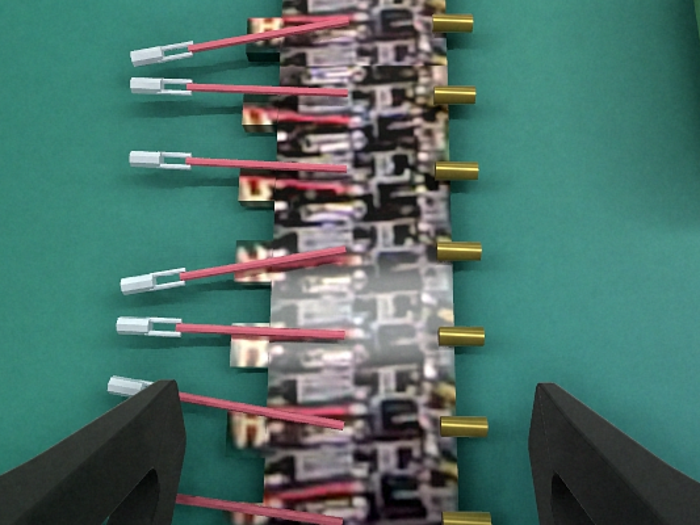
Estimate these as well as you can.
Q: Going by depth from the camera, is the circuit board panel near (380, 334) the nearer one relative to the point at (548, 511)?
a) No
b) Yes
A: a) No
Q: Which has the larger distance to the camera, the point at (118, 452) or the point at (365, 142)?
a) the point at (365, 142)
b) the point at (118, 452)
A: a) the point at (365, 142)
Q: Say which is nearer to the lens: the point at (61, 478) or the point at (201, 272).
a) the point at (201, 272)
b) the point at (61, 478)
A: b) the point at (61, 478)
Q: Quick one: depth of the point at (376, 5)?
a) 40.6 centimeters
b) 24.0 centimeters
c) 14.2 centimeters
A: c) 14.2 centimeters
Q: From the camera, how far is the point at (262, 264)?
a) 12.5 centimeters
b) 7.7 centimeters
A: a) 12.5 centimeters
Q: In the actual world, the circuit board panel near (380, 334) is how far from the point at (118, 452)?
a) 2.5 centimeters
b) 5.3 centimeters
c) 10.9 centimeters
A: b) 5.3 centimeters
